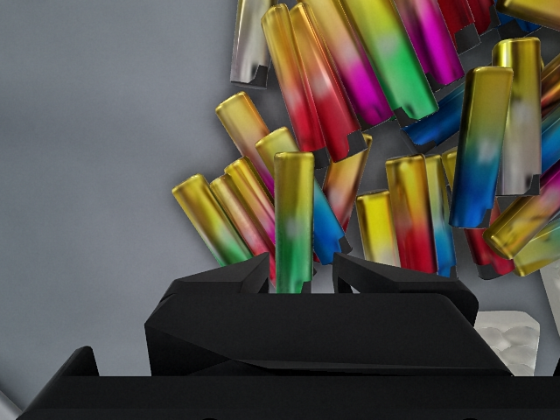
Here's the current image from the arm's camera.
Along the viewing direction, how far away is the green-gold lighter seen at (371, 15)? Measure in centimetres. Answer in a sentence.
The camera is separated from the green-gold lighter seen at (371, 15) by 14.6 cm.

Along the viewing direction, how far away is the yellow lighter seen at (372, 211)? Measure in centimetres. Answer in a sentence.
The camera is separated from the yellow lighter seen at (372, 211) by 17.8 cm.

Along the viewing direction, how far away is the red-gold lighter seen at (412, 238)? Measure in centimetres. Answer in a sentence.
The camera is separated from the red-gold lighter seen at (412, 238) by 17.5 cm.

Along the viewing direction, how far away is pixel (500, 80)? Measure in centimetres. Answer in a sentence.
The camera is separated from pixel (500, 80) by 14.4 cm.

Along the viewing direction, how far away is the blue-gold lighter seen at (479, 167)? Measure in centimetres. Answer in a sentence.
The camera is separated from the blue-gold lighter seen at (479, 167) by 15.2 cm.

